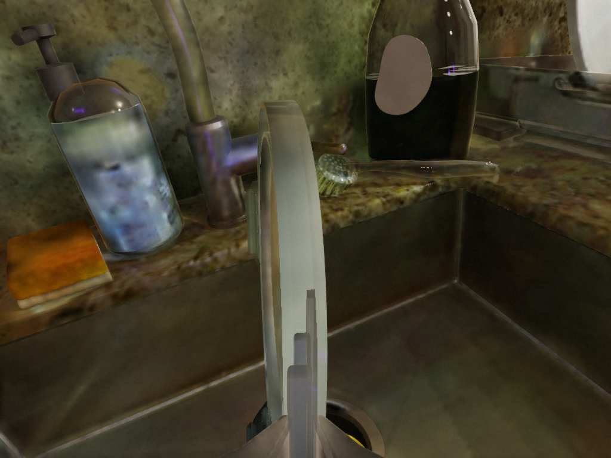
> As seen in the photo, which lies farther from the camera: the blue soap bottle seen at x=125, y=196 or the round lid seen at x=303, y=376?
the blue soap bottle
> Distance between the orange sponge seen at x=51, y=252 and the tap lever seen at x=341, y=147 please
around 0.279 meters
> Work out whether the tap lever seen at x=341, y=147 or the surface at x=484, y=105 is the more distant one.
the surface at x=484, y=105
> Estimate depth: the dish brush seen at x=345, y=172.
around 0.431 meters
> Length of the straight line joining the surface at x=585, y=178 and the blue soap bottle seen at x=125, y=196?
around 0.446 meters
> Work out whether the surface at x=348, y=344 or the orange sponge seen at x=51, y=252 is the more distant one.
the surface at x=348, y=344
> Measure the straight-line distance from the surface at x=155, y=308 to the round lid seen at x=303, y=376.
around 0.320 meters
